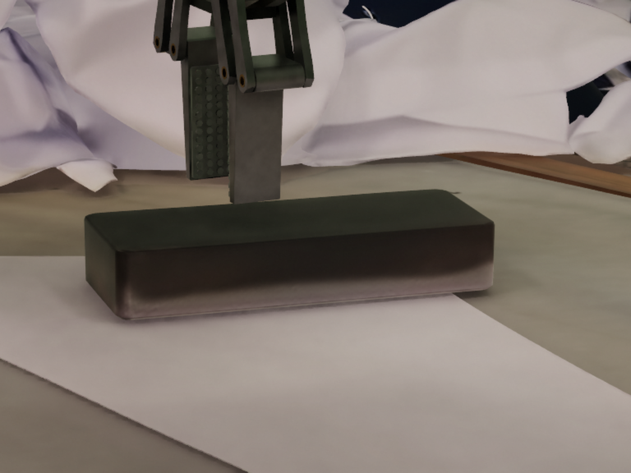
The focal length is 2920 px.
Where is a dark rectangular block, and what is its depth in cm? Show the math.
Location: (312, 242)
Edge pixels: (85, 268), (494, 239)
Span in the image = √((494 - 85)² + (268 - 239)²) = 410 px
Actual span ≈ 19.0 cm
Depth = focal length × actual span / span in the image = 2920 × 19.0 / 410 = 135.3 cm
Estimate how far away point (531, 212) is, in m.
1.525
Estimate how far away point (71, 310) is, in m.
1.332
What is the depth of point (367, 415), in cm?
119.1
